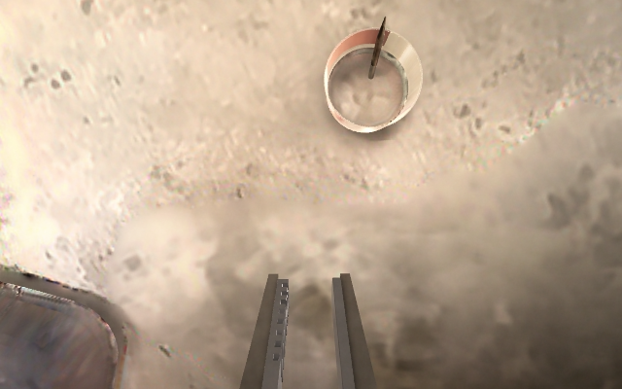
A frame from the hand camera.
- is the point at [217, 387] more distant from the lens than the clear cup at [349, 89]
- yep
- is the point at [8, 384] more distant from the lens than the point at [76, 297]
- nope
- Give the depth of the point at [425, 356] relative to the camera. Measure in millimeters. Tell me briefly.
- The depth is 259 millimeters.
- How far is the clear cup at [349, 89] to the point at [217, 387], in millimeters? Tell me briefly.
- Just about 277 millimeters.
- what is distance of the point at [457, 97] to the camera
Measure in millimeters. Tell me briefly.
- Its depth is about 235 millimeters.
- Camera distance of the point at [437, 319], in millimeters? Tell me briefly.
- Looks like 255 millimeters.
